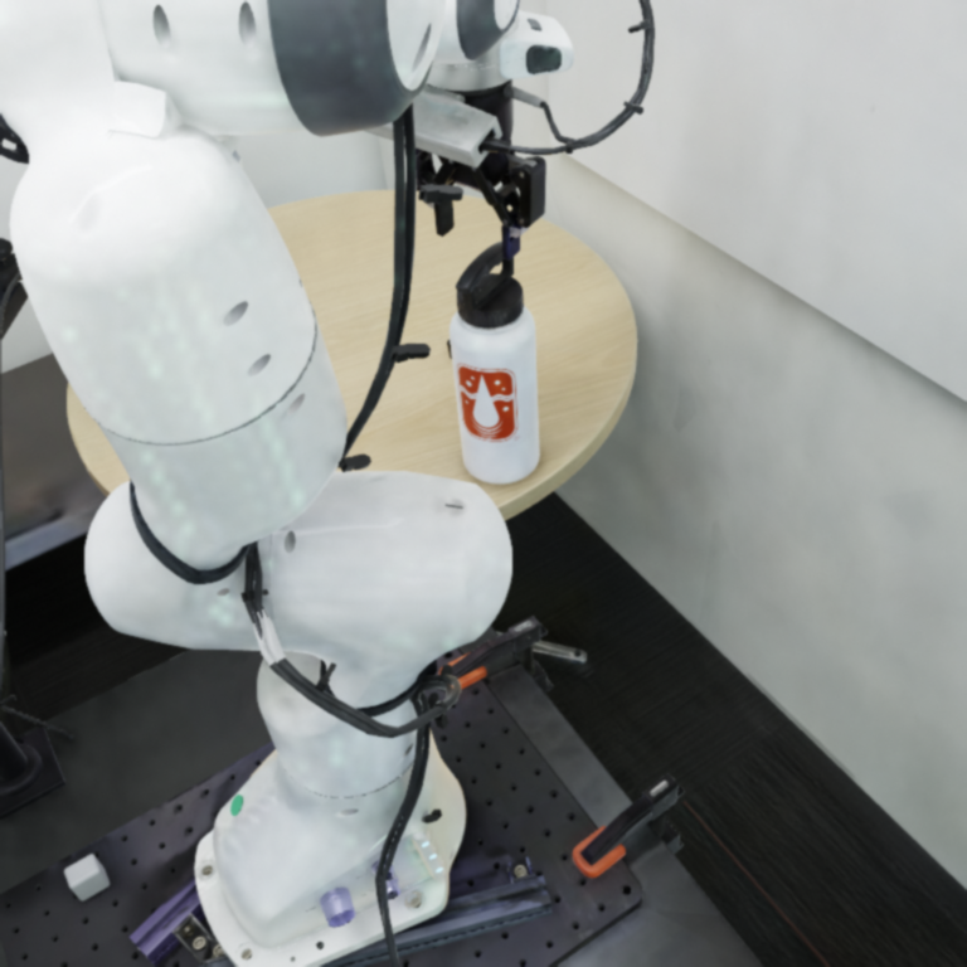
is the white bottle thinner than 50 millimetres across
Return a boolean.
False
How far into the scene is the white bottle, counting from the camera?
About 1156 millimetres
